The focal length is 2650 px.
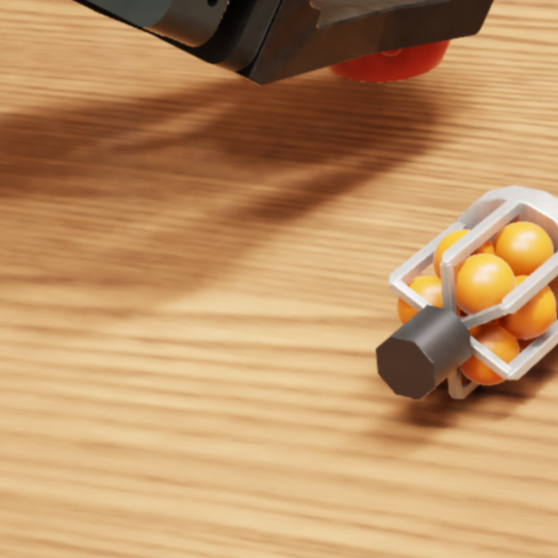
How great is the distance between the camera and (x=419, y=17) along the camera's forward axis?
557mm

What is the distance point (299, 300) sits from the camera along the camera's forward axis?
0.526 metres

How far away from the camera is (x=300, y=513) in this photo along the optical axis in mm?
454

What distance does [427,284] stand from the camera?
0.481 m

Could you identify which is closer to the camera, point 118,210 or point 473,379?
point 473,379

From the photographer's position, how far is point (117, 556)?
1.468ft

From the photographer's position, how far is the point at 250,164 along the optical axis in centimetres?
58.6

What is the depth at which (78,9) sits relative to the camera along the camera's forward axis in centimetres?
68.2

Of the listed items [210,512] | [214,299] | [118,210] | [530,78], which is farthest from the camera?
[530,78]

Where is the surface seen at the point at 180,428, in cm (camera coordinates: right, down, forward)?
(-1.8, 2.7, 48.4)

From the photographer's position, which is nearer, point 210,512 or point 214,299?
point 210,512

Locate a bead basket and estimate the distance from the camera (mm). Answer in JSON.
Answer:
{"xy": [478, 292], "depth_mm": 470}

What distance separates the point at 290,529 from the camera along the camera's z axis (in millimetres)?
450

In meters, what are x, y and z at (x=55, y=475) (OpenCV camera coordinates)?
(-0.040, 0.035, 0.473)

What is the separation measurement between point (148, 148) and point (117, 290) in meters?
0.070

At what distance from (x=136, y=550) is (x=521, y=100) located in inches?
7.69

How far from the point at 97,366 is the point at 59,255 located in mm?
52
